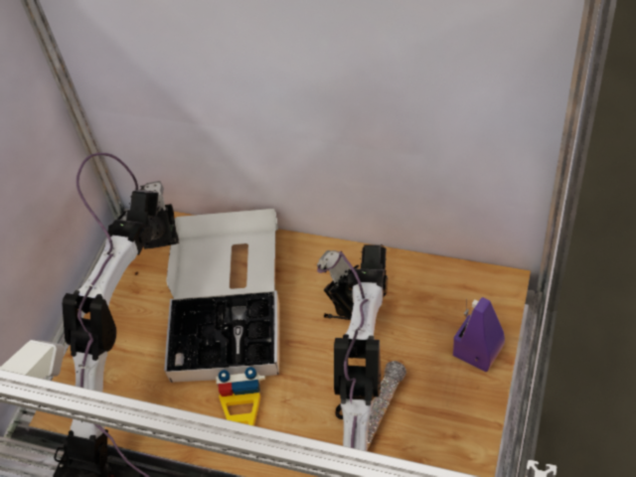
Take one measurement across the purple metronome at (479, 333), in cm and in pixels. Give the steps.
True span ≈ 10.9 cm
Edge pixels: (461, 327), (504, 341)
Apparent span = sqrt((504 - 461)^2 + (341 - 327)^2) = 45 px
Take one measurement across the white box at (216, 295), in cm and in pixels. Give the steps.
True span ≈ 27.4 cm
Edge pixels: (172, 295), (278, 295)
Apparent span = 278 - 172 = 106 px
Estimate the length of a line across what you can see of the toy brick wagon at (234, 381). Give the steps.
True span ≈ 11.6 cm
Edge pixels: (216, 384), (265, 378)
Apparent span = sqrt((265 - 216)^2 + (384 - 378)^2) = 49 px
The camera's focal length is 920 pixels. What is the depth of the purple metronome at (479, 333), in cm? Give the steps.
Distance = focal length * true span / apparent span = 920 * 10.9 / 45 = 222.8 cm
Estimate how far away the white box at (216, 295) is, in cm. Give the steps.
Distance = focal length * true span / apparent span = 920 * 27.4 / 106 = 237.8 cm
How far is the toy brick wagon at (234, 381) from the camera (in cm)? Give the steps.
Distance = focal length * true span / apparent span = 920 * 11.6 / 49 = 217.8 cm
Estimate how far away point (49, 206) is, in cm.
231.6
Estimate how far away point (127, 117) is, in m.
2.327
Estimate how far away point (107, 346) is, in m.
1.962
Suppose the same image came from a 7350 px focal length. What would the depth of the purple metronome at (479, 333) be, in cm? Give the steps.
Distance = focal length * true span / apparent span = 7350 * 10.9 / 45 = 1780.3 cm
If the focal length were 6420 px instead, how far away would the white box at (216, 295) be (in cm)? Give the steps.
Distance = focal length * true span / apparent span = 6420 * 27.4 / 106 = 1659.5 cm
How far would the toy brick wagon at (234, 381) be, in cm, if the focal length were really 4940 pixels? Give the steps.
Distance = focal length * true span / apparent span = 4940 * 11.6 / 49 = 1169.5 cm
